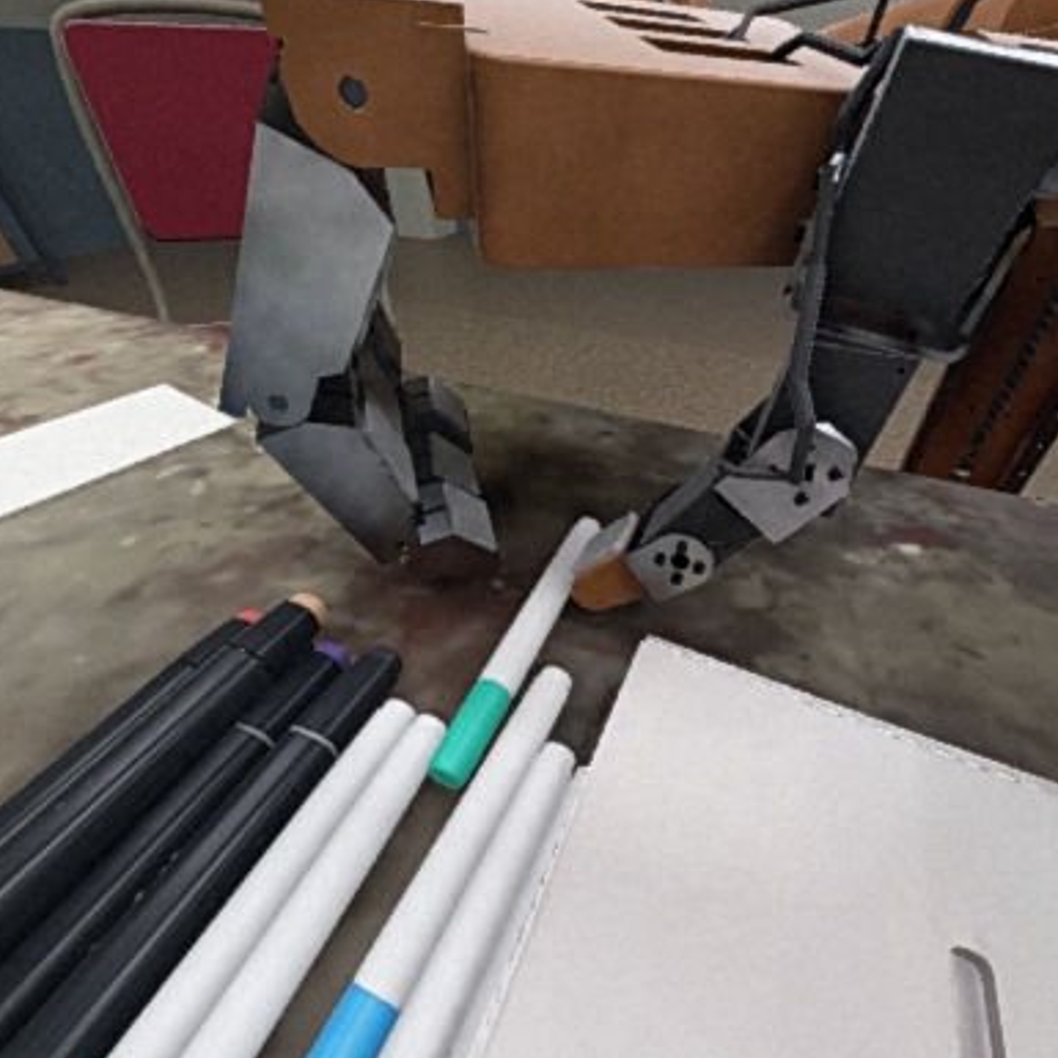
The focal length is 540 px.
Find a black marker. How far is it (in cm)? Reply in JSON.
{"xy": [199, 710], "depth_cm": 14.4}
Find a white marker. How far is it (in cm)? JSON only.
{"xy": [509, 674], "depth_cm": 17.6}
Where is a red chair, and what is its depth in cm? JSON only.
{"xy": [166, 81], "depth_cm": 89.8}
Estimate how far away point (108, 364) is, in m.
0.385
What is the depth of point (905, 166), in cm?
9.9
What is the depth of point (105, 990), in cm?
11.1
